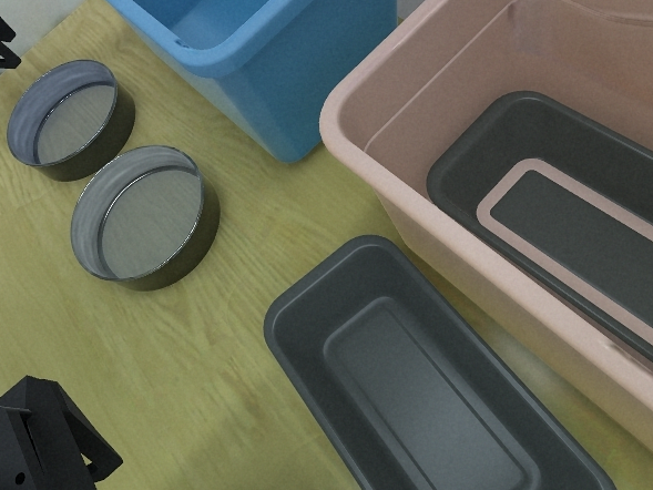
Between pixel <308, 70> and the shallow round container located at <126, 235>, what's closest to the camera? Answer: pixel <308, 70>
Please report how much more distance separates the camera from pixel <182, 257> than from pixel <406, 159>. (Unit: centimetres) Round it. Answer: 8
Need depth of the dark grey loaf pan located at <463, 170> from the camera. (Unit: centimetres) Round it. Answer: 41
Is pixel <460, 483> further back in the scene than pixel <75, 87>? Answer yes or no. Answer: No
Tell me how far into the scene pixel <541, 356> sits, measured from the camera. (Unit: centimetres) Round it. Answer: 37
